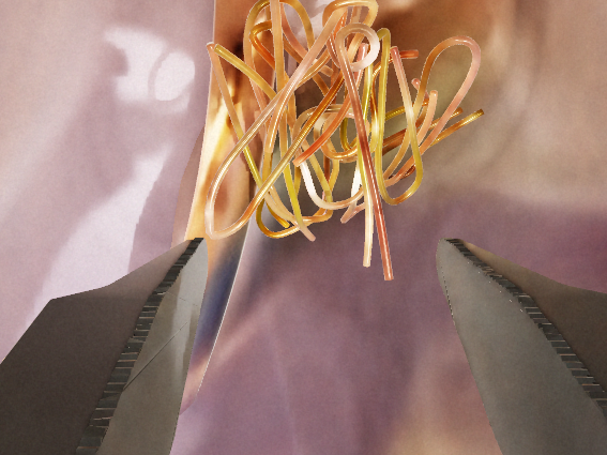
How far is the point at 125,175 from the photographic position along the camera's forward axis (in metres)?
0.196

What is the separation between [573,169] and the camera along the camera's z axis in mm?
141

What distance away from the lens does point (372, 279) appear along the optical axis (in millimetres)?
209

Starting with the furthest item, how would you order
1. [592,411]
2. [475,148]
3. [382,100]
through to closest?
[475,148] > [382,100] > [592,411]

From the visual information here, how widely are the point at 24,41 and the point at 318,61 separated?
56 millimetres

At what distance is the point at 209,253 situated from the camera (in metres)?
0.163

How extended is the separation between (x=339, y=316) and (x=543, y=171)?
0.286ft

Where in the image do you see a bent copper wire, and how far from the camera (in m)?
(342, 58), 0.105 m

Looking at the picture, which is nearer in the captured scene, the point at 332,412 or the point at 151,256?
the point at 332,412

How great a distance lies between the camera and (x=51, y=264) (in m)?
0.166

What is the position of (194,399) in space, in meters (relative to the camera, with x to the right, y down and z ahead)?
(-0.034, 0.053, 0.171)

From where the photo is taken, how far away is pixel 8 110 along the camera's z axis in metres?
0.100

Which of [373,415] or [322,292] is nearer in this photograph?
[373,415]

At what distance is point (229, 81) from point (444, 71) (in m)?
0.062

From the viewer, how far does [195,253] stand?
0.288 feet

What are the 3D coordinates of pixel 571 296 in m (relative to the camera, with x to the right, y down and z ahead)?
(0.032, 0.008, 0.068)

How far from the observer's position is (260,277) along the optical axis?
0.211 meters

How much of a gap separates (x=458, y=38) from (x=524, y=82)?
0.055 meters
